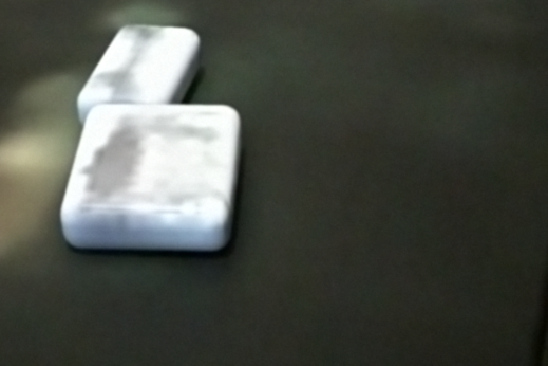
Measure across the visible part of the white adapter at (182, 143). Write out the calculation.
Actual size ≈ 3.6 cm
Edge pixels: (82, 132), (240, 150)
Size in the image = sqrt((240 - 82)^2 + (150 - 132)^2) = 159 px
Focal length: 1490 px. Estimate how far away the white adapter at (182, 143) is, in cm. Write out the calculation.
Distance from the camera = focal length * actual size / size in the image = 1490 * 3.6 / 159 = 33.7 cm
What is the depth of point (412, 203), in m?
0.33
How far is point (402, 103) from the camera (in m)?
0.36
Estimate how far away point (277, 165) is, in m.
0.34
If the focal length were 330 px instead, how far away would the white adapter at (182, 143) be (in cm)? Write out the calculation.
Distance from the camera = focal length * actual size / size in the image = 330 * 3.6 / 159 = 7.5 cm
